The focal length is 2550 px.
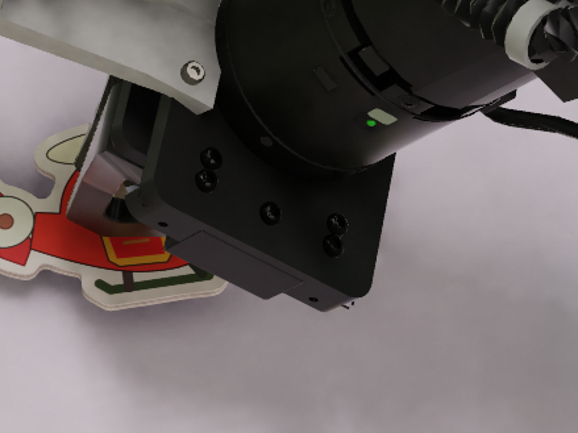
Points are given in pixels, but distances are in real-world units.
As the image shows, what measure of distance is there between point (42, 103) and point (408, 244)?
11.4 cm

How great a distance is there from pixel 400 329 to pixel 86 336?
8.9 centimetres

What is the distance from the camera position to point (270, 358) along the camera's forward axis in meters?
0.715

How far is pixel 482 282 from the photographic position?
73.1cm

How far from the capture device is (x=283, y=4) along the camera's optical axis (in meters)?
0.589

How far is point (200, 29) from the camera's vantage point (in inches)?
24.02

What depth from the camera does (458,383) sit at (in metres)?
0.717

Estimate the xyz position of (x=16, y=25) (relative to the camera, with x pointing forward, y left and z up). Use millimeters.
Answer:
(601, 64, 45)

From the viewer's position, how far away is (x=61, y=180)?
715 millimetres

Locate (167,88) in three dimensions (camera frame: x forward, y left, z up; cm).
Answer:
(60.2, 2.9, 3.0)

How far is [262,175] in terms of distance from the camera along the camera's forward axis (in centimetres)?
61.4

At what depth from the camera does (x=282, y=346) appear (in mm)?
717

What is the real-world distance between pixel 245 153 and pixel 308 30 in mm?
44

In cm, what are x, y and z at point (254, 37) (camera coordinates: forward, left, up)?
(59.7, 0.8, 4.2)

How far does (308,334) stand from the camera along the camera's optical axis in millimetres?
720

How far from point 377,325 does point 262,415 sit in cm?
4.3
